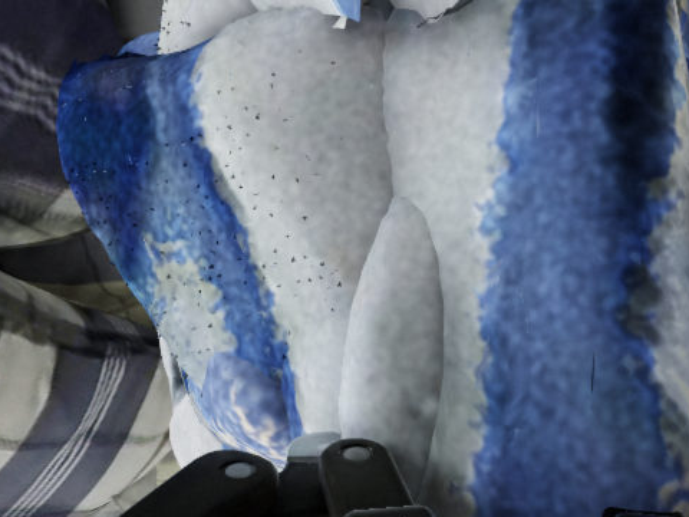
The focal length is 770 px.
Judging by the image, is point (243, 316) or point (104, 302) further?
point (104, 302)

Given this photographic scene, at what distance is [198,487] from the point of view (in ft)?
0.364

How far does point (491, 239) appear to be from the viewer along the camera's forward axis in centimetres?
12.9

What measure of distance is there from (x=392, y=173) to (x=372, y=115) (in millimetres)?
12

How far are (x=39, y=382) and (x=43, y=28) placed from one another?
0.892 feet

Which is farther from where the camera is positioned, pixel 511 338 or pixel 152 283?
pixel 152 283

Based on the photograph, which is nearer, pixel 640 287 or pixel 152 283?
pixel 640 287

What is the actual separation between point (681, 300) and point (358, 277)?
0.055 m

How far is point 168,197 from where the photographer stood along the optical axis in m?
0.165

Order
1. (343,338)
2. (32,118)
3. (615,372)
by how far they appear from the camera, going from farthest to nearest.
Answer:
(32,118) → (343,338) → (615,372)

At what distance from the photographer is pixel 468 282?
13.1 centimetres

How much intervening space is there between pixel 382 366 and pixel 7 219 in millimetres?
575

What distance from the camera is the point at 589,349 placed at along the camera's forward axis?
4.58 inches

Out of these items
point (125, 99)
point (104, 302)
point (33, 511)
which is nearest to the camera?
point (125, 99)

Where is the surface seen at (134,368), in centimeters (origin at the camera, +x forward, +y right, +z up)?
(73.4, -19.9, -10.4)

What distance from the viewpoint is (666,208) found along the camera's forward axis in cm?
11.7

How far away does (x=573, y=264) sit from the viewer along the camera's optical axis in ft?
0.393

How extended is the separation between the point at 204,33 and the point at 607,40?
3.45 inches

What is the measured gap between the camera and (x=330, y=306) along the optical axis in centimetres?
14.6

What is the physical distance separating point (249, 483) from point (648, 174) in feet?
0.248

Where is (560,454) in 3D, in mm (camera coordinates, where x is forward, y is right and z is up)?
(115, 32, -29)

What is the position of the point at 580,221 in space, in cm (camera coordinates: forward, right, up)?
(11.9, 3.7, 0.6)

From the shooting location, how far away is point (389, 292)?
0.135 m
